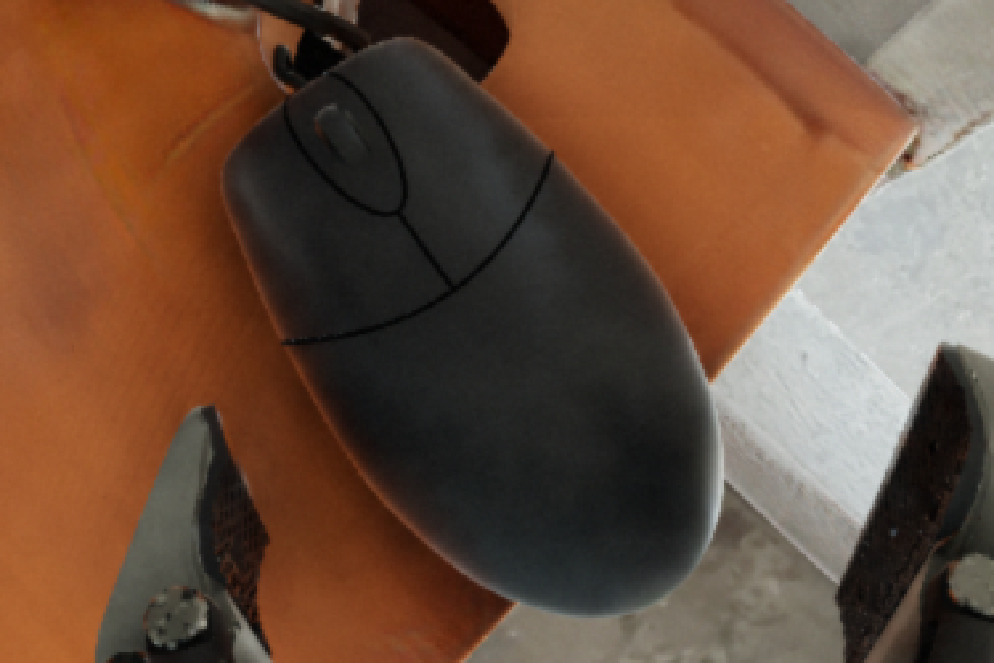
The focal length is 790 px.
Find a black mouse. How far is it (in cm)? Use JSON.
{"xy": [459, 322], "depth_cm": 11.1}
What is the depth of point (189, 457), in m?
0.105
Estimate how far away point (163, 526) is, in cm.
9.6
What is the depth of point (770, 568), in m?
0.902
